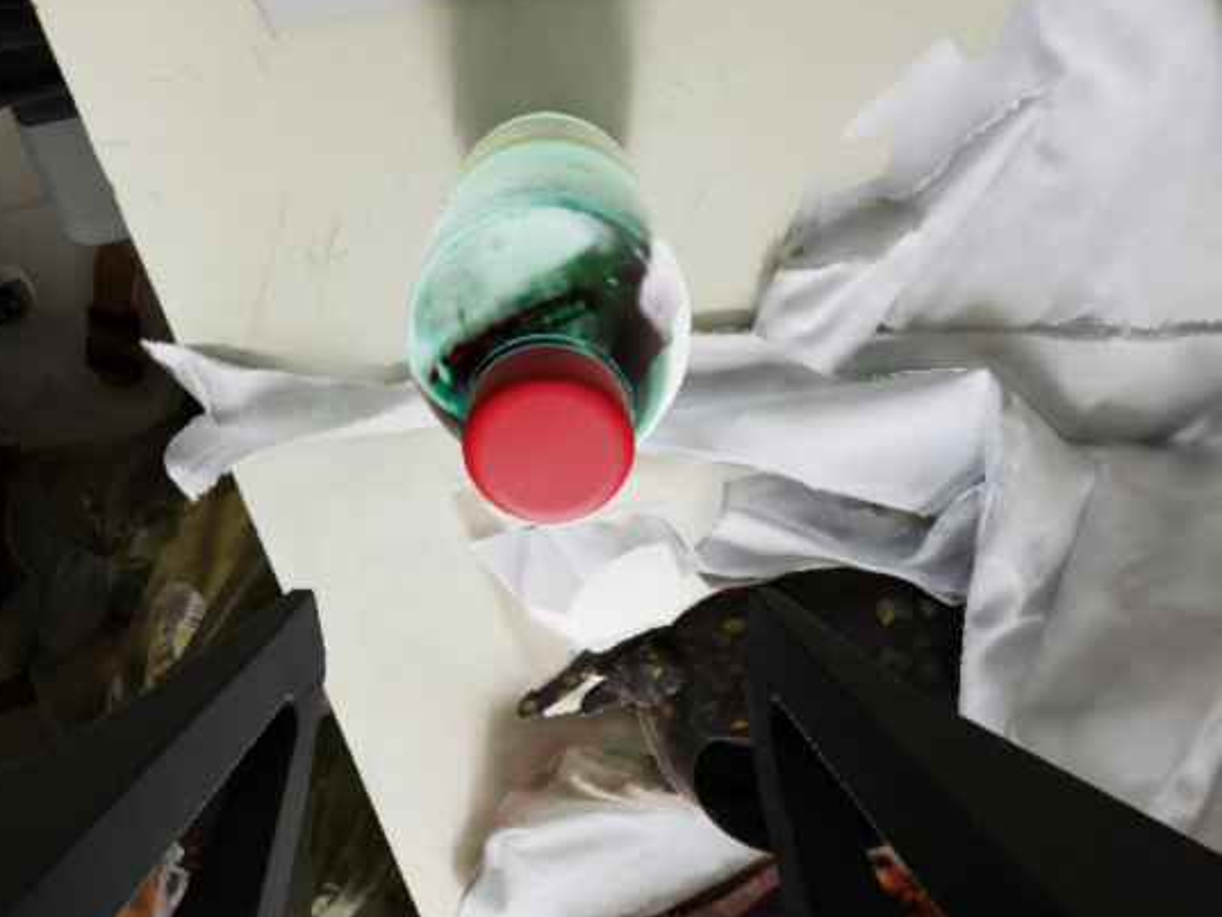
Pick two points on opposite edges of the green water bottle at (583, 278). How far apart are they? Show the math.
Actual span ≈ 5.9 cm
Edges: (411, 278), (682, 278)
Apparent span = 682 - 411 = 271 px
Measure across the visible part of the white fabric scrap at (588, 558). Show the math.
Actual span ≈ 8.6 cm
Edges: (503, 583), (677, 533)
Apparent span = √((677 - 503)² + (583 - 533)²) = 181 px
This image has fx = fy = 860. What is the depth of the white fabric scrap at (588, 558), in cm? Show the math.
Depth = focal length × actual span / apparent span = 860 × 8.6 / 181 = 40.9 cm
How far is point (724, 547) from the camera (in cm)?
39.0
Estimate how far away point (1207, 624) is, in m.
0.320
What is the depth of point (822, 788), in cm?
9.9
